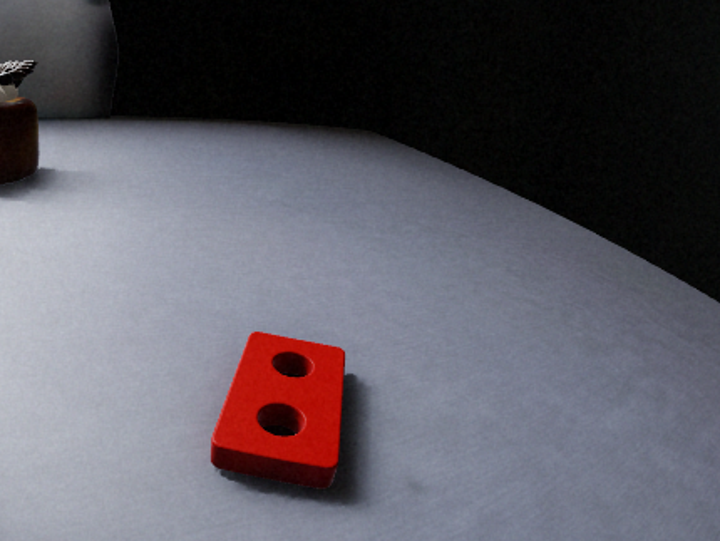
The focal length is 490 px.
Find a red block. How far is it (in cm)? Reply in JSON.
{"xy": [235, 443], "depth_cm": 8.9}
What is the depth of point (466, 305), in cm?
17.7
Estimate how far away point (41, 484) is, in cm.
7.5
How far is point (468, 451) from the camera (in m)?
0.106
